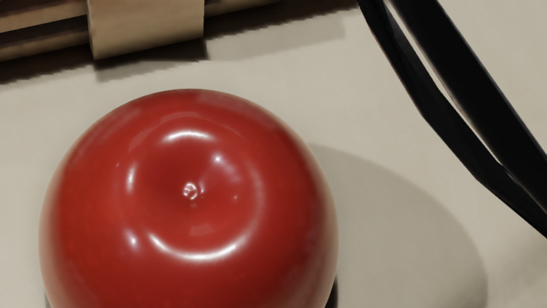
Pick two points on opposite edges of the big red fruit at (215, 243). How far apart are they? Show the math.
True size ≈ 7.3 cm
Endpoints: (38, 243), (339, 243)
Size in pixels = 339 - 38 = 301 px
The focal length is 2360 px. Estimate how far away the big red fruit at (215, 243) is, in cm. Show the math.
Depth = focal length * true size / size in pixels = 2360 * 7.3 / 301 = 57.2 cm
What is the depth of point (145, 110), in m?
0.571
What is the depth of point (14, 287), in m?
0.618
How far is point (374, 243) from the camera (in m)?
0.624
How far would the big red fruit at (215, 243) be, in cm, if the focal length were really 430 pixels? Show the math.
Depth = focal length * true size / size in pixels = 430 * 7.3 / 301 = 10.4 cm
